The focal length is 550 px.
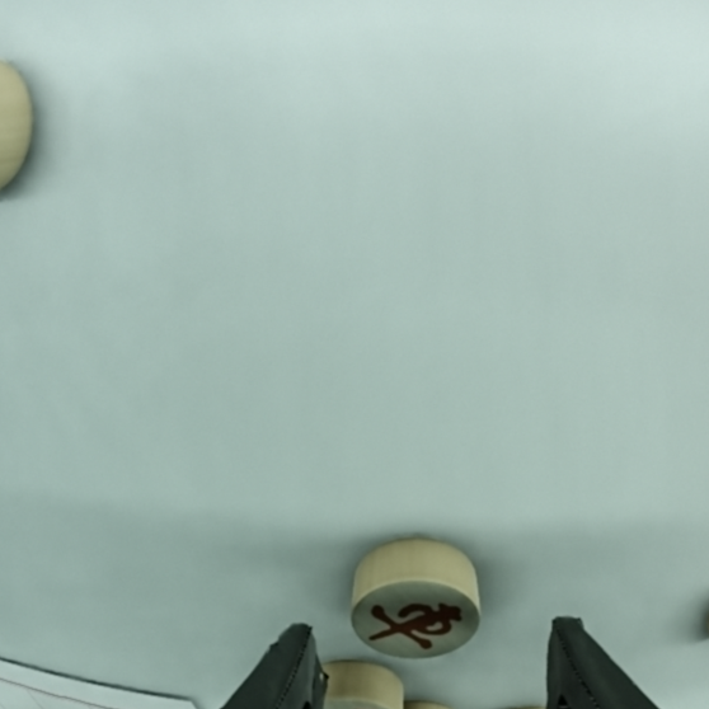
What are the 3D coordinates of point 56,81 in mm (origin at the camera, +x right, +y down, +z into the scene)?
(-51, -45, 74)

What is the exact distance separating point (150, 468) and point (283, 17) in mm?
83

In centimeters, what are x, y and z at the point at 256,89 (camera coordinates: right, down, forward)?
(-1.5, -3.9, 7.3)

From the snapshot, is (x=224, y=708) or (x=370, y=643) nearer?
(x=224, y=708)

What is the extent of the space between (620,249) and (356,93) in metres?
0.05

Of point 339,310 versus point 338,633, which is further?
point 338,633

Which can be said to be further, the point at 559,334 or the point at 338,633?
the point at 338,633

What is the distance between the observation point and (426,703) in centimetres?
12.3

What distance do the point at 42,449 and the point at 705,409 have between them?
13.3cm

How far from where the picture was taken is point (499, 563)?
10.3 centimetres

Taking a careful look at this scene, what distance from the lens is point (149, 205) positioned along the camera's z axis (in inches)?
3.21

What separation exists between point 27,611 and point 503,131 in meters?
0.17

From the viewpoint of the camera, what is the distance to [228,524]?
0.10 metres

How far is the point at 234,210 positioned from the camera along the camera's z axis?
81mm

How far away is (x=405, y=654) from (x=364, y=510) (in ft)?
0.11

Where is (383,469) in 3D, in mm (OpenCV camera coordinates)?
(5, 21, 96)

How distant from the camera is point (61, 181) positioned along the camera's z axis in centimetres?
8.1

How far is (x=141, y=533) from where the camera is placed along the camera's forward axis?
110 mm

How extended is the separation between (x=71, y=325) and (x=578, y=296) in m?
0.09

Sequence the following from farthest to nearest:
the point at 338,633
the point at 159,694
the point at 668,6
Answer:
the point at 159,694, the point at 338,633, the point at 668,6

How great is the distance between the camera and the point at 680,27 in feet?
0.20

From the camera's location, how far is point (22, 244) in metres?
0.09

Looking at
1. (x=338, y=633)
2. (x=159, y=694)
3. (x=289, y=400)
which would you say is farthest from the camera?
(x=159, y=694)
